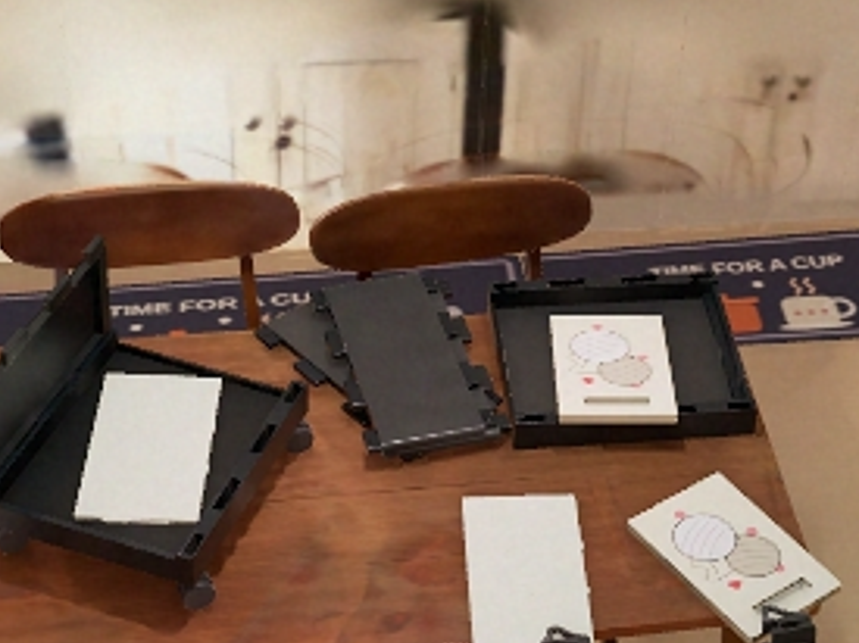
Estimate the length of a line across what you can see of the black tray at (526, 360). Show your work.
Physical size ≈ 38.0 cm
Edge pixels: (496, 366), (736, 351)
Apparent size = √((736 − 496)² + (366 − 351)²) = 240 px
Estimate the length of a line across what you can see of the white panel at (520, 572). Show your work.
Physical size ≈ 16.3 cm
Edge pixels: (468, 577), (584, 568)
Apparent size = √((584 − 468)² + (577 − 568)²) = 116 px
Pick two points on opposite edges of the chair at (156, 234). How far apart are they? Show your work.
Physical size ≈ 36.7 cm
Edge pixels: (19, 203), (252, 256)
Apparent size = √((252 − 19)² + (256 − 203)²) = 239 px
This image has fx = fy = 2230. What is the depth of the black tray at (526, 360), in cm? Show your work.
Depth = focal length × physical size ÷ apparent size = 2230 × 38.0 ÷ 240 = 353.1 cm
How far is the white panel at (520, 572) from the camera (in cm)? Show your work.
Depth = focal length × physical size ÷ apparent size = 2230 × 16.3 ÷ 116 = 313.4 cm
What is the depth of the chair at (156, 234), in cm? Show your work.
Depth = focal length × physical size ÷ apparent size = 2230 × 36.7 ÷ 239 = 342.4 cm
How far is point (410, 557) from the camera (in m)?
3.161
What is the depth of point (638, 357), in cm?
345.1
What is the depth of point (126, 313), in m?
4.557
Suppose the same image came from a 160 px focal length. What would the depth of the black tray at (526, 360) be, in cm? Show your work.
Depth = focal length × physical size ÷ apparent size = 160 × 38.0 ÷ 240 = 25.3 cm
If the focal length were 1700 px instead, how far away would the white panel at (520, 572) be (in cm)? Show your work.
Depth = focal length × physical size ÷ apparent size = 1700 × 16.3 ÷ 116 = 238.9 cm
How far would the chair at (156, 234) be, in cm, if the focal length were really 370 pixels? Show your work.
Depth = focal length × physical size ÷ apparent size = 370 × 36.7 ÷ 239 = 56.8 cm
